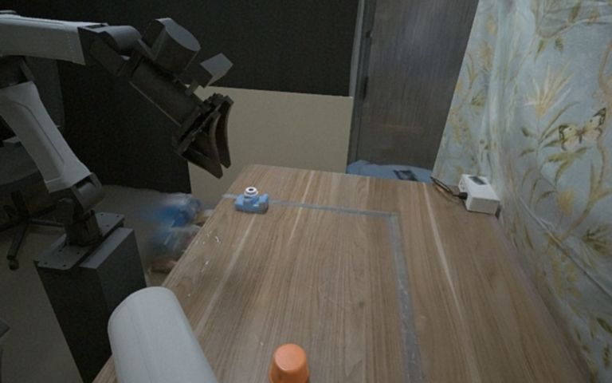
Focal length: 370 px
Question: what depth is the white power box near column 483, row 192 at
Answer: 990 mm

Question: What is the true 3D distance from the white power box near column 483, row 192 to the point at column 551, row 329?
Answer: 418 mm

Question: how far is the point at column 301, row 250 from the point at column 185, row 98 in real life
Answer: 406 mm

